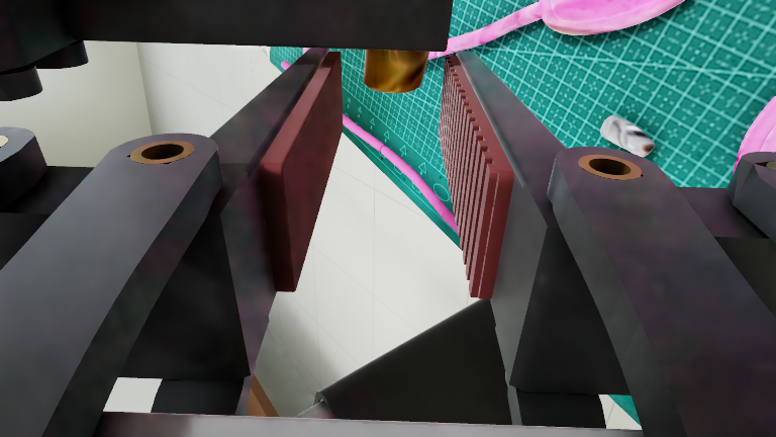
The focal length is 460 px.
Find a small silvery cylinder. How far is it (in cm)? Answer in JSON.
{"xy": [643, 147], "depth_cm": 19.1}
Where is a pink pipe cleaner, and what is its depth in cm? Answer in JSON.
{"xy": [420, 181], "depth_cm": 31.3}
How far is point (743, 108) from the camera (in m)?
0.17
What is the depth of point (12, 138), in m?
0.05
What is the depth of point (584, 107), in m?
0.21
